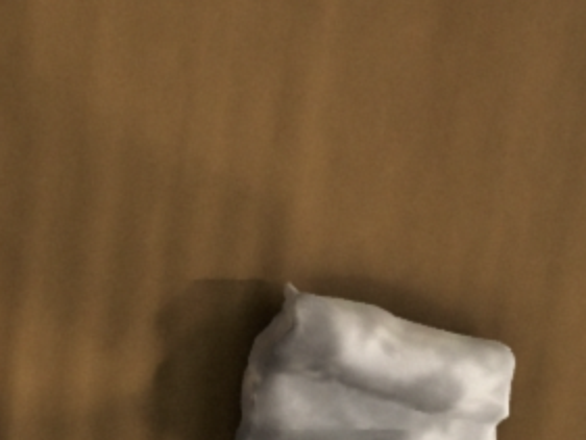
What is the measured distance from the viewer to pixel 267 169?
7.63 inches

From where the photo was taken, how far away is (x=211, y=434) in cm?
20.1

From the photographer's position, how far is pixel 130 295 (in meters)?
0.196

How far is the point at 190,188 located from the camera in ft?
0.635

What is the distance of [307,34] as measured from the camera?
19.0 cm

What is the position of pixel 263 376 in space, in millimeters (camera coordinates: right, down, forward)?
(-3, 16, 191)

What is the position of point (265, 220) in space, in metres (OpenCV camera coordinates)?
(-0.003, 0.000, 0.195)

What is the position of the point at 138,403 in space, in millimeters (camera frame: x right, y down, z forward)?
(-17, 20, 199)

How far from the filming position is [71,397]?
19.8cm

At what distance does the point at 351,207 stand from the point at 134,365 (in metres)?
0.029

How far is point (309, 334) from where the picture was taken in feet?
0.614

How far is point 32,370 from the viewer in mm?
197

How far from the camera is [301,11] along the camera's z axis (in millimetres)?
190
